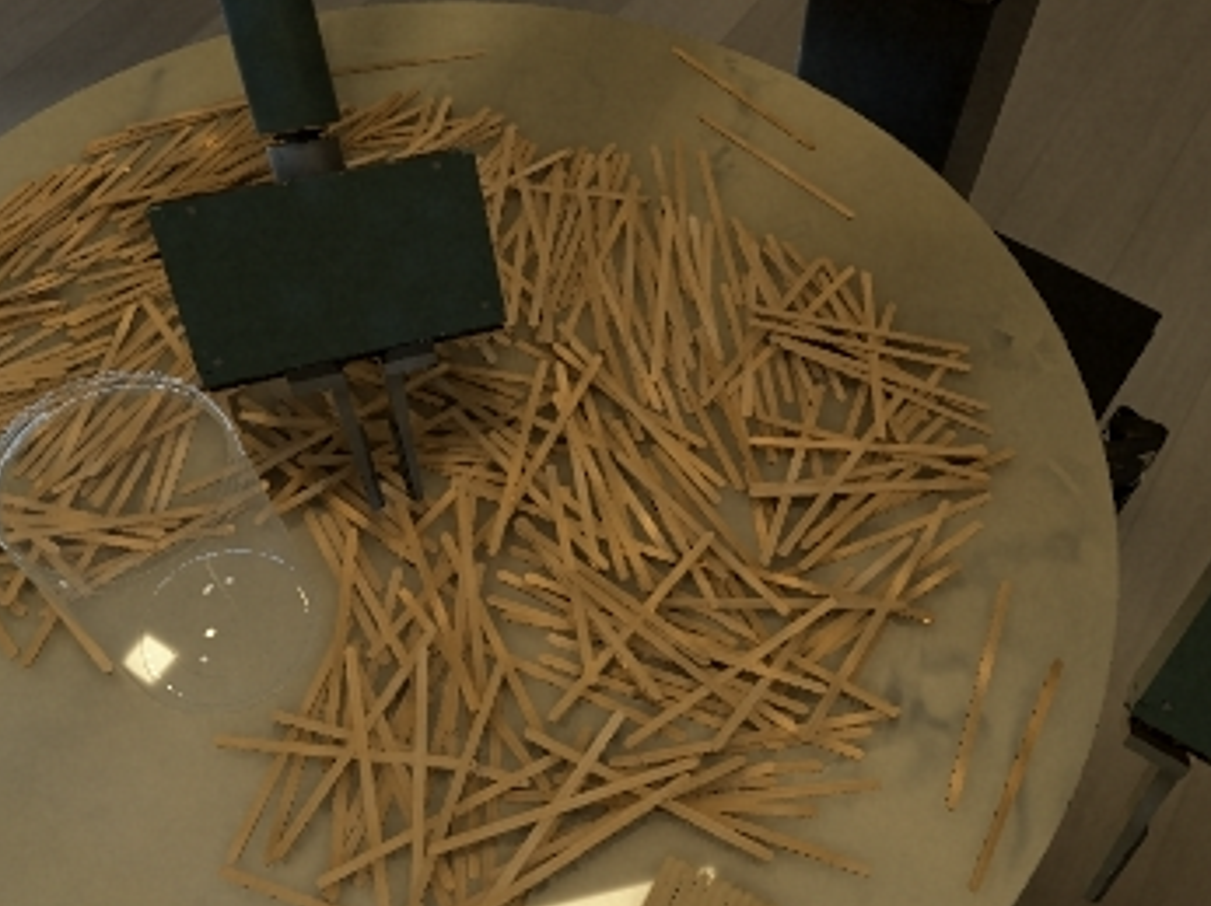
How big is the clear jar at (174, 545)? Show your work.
Actual size ≈ 17.5 cm
Opposite edges: (35, 405), (300, 671)
Size in pixels = √((300 − 35)² + (671 − 405)²) = 375 px
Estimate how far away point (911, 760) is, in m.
0.586
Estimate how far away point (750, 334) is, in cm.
70.3
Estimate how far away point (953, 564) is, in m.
0.632
